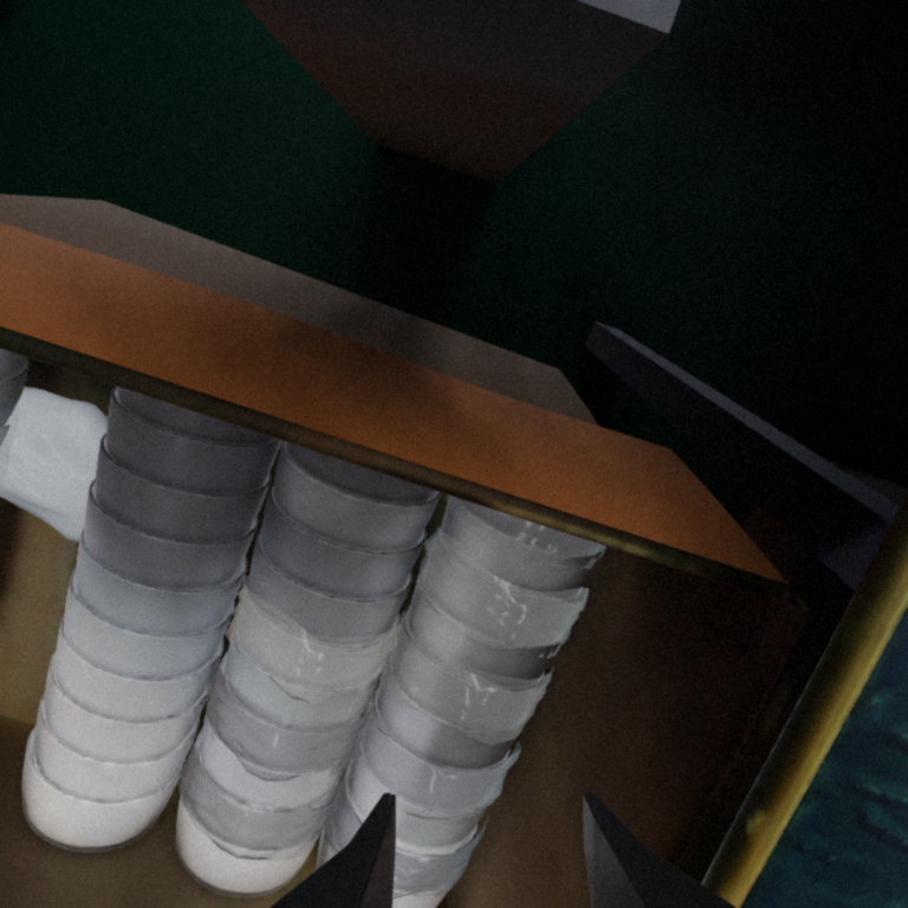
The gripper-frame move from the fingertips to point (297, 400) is 79 mm left, 116 mm up and 173 mm forward.
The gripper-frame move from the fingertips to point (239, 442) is 148 mm left, 106 mm up and 337 mm forward.
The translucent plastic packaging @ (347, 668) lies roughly 385 mm from the fingertips.
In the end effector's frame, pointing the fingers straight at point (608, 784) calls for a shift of 83 mm right and 98 mm down.
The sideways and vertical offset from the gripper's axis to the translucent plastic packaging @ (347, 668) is 82 mm left and 47 mm down.
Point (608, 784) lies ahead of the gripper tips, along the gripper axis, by 295 mm.
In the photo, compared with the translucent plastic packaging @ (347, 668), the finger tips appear lower.
